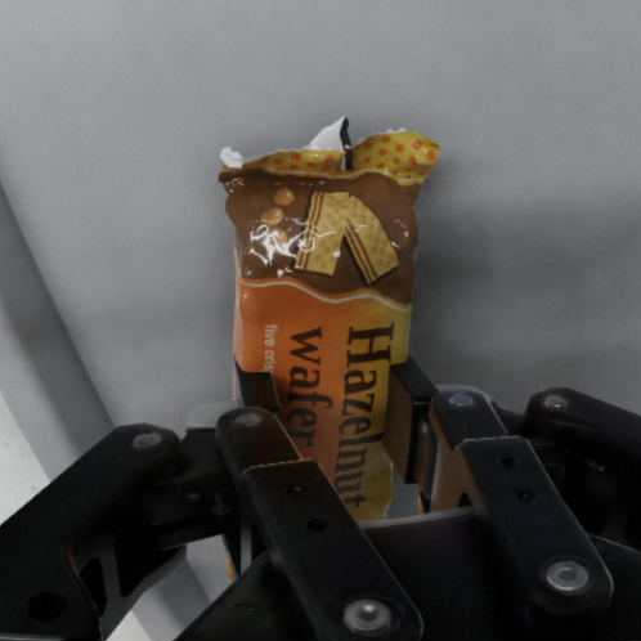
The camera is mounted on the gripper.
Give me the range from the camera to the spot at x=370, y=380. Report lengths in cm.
about 15.4 centimeters
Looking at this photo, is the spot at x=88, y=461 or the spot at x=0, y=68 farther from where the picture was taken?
the spot at x=0, y=68
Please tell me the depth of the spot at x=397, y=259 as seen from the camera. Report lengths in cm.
about 14.6 centimeters
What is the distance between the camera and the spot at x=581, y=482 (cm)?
about 13.5 centimeters
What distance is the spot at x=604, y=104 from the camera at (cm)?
about 18.7 centimeters
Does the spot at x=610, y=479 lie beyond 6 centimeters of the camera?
yep
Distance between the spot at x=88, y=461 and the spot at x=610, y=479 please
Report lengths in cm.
about 9.8 centimeters
